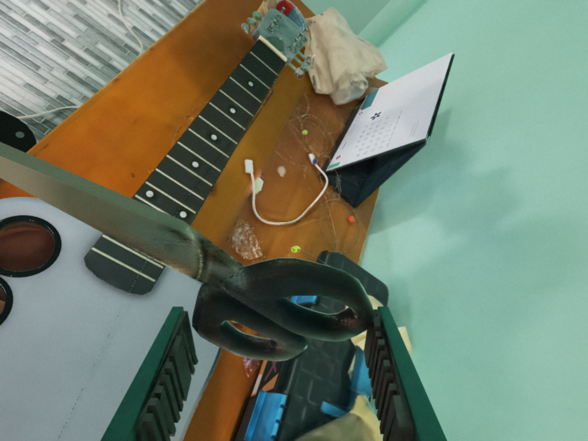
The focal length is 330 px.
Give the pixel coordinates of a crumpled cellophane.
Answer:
[241,239]

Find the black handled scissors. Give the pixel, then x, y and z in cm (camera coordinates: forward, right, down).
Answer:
(250,292), at (10.7, -1.4, 2.3)

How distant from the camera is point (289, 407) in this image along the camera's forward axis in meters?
0.322

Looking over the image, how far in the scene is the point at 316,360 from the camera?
35.4cm

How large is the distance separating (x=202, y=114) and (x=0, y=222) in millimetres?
204

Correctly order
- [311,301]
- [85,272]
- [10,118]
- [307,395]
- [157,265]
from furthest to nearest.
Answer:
[10,118], [311,301], [307,395], [157,265], [85,272]

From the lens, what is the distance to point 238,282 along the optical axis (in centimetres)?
10.4

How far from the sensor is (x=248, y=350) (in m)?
0.139

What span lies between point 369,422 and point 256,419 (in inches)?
4.57

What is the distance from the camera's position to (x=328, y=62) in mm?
620

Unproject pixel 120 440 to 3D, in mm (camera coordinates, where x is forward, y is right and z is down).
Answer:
(86, -45, 56)

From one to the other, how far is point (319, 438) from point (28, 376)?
245 mm

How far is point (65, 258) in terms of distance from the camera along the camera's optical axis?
0.863ft

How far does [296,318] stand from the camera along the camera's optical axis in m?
0.120

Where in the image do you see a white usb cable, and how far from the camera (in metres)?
(247,163), 0.498 metres

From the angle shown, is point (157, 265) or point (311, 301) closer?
point (157, 265)

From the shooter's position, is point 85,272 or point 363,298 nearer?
point 363,298

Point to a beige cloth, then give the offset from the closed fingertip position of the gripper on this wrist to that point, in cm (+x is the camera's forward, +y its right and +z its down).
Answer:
[349,65], offset (47.6, 10.7, -32.8)

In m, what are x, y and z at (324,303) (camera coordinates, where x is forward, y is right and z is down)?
(0.383, 0.035, 0.095)

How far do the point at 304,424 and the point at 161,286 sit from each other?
0.192 meters

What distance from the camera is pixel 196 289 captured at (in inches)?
12.26

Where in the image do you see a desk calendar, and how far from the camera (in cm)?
(402, 101), 56.9 cm
